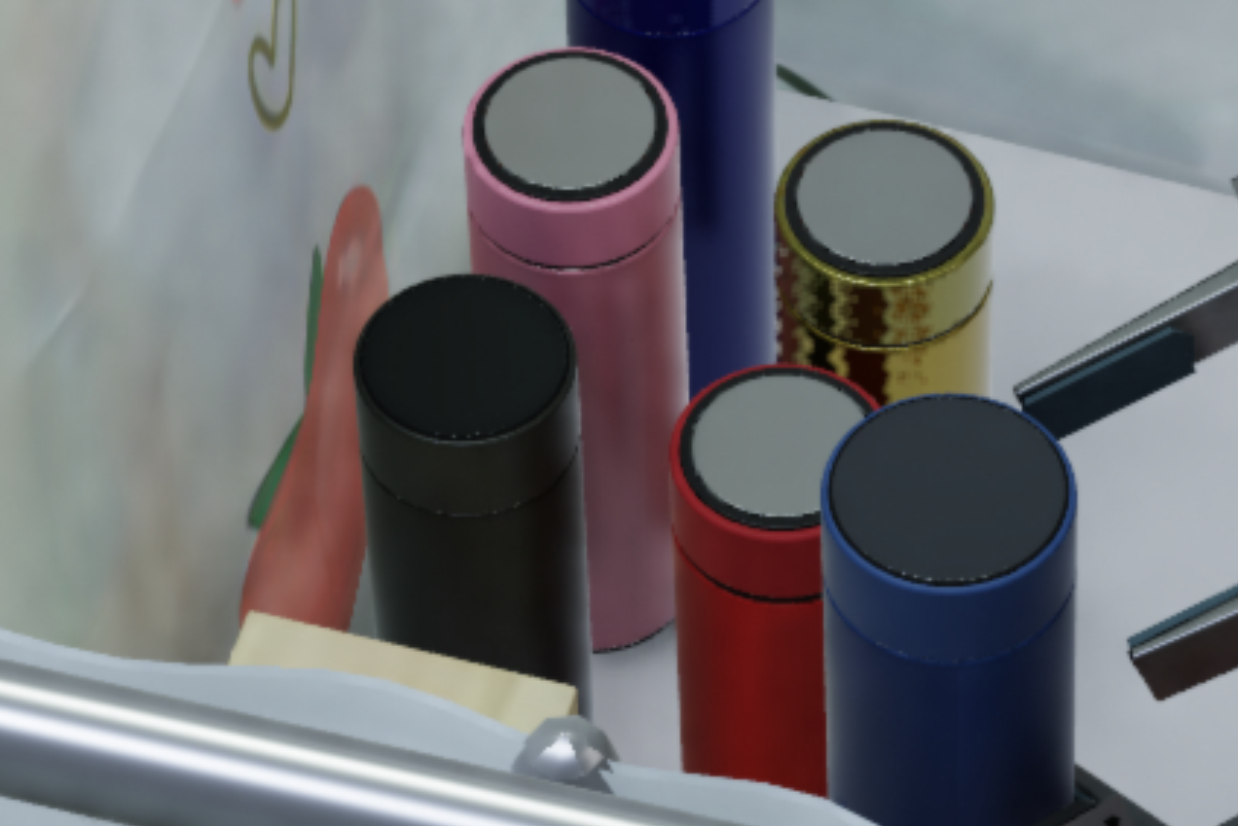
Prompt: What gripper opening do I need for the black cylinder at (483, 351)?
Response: 0.2ft

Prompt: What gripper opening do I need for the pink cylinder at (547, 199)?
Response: 0.2ft

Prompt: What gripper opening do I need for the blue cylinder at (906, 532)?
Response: 0.2ft

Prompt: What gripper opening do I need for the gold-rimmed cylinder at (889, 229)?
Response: 0.2ft

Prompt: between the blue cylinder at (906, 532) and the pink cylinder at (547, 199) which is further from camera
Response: The pink cylinder

